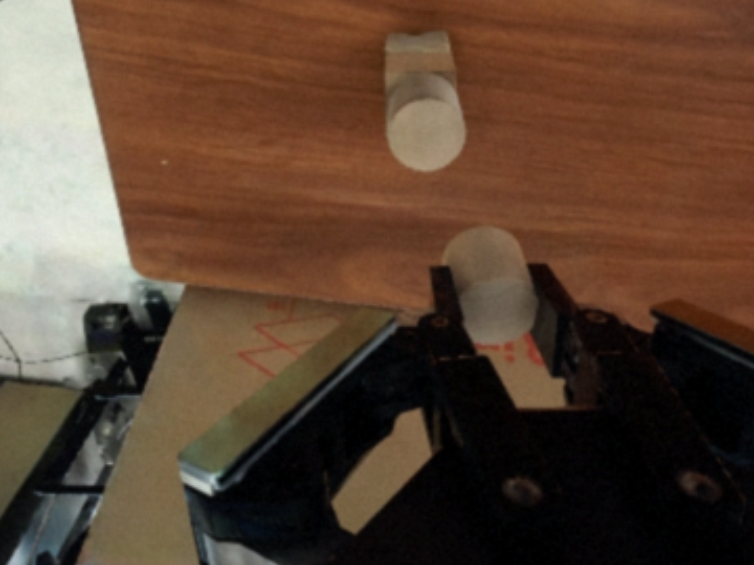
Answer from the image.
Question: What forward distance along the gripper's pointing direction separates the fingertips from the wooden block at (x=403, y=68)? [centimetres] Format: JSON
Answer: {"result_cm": 5.5}

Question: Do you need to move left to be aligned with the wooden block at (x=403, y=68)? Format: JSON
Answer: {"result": true}

